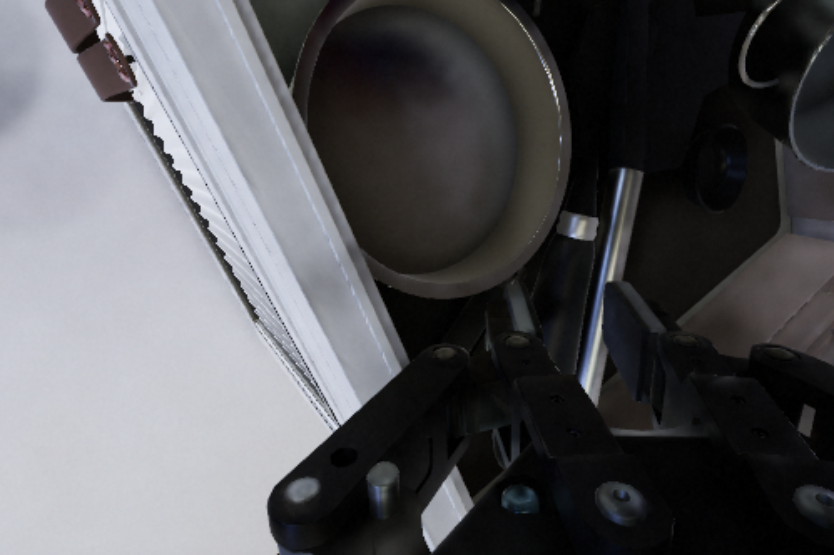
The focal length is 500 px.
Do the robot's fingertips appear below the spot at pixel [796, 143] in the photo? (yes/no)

Yes.

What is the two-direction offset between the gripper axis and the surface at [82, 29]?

Left 7.3 in, up 3.7 in.

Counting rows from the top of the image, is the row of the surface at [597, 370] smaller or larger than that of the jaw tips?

Larger.

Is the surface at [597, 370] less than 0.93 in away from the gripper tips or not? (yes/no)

No.

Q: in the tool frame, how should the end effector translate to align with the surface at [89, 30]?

Left 7.1 in, up 3.7 in.

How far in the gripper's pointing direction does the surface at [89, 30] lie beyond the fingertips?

About 2.2 in.

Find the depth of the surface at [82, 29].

About 7.8 in.

